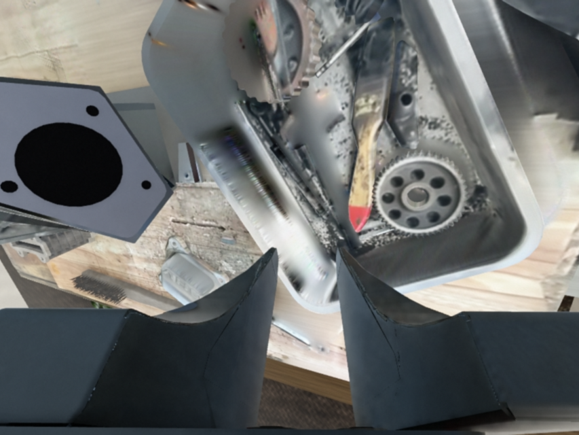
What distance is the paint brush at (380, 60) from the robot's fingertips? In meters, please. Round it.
0.15

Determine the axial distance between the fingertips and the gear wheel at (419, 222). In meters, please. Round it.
0.06

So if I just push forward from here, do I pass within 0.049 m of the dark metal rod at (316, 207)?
no

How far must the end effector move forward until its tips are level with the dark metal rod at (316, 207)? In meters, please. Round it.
0.10

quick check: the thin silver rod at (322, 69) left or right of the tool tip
right

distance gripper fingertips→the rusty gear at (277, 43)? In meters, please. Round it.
0.17

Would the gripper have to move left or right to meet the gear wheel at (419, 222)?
right

